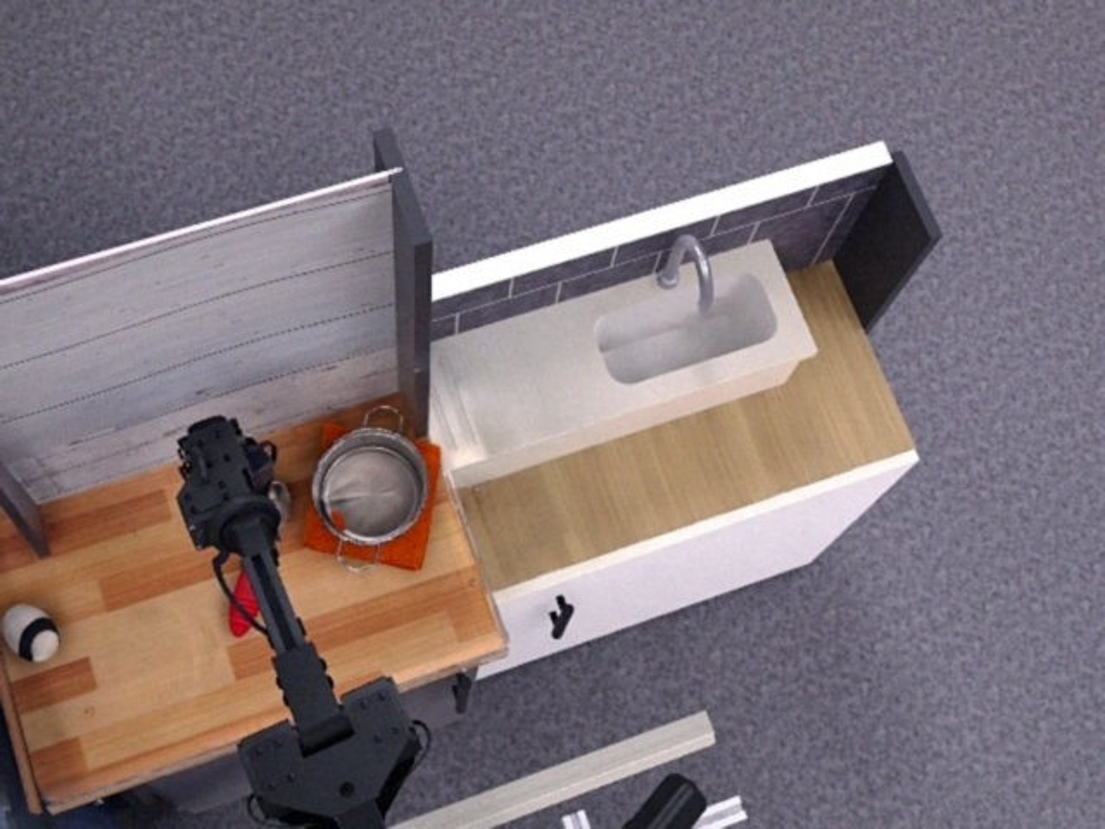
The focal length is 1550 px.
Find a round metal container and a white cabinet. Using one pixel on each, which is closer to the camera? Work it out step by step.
Round metal container: pixel (384, 503), depth ≈ 135.6 cm
White cabinet: pixel (757, 546), depth ≈ 169.6 cm
Depths: 135.6 < 169.6
Closer: round metal container
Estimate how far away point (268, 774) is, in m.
0.916
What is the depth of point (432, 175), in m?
2.136
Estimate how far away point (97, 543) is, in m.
1.332
